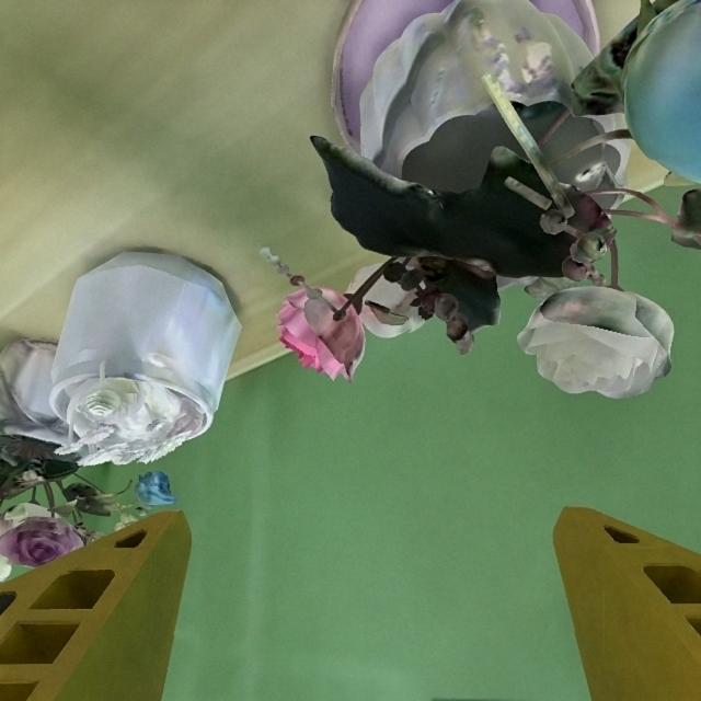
* **the surface at 53,60 sideways distance from gripper:** 5 in to the left.
* **approach-axis distance from fingertips to the surface at 53,60:** 7 in.
* **fingers to the surface at 121,67 forward along the approach axis:** 7 in.
* **the surface at 121,67 side-to-side offset relative to the gripper:** 4 in to the left.
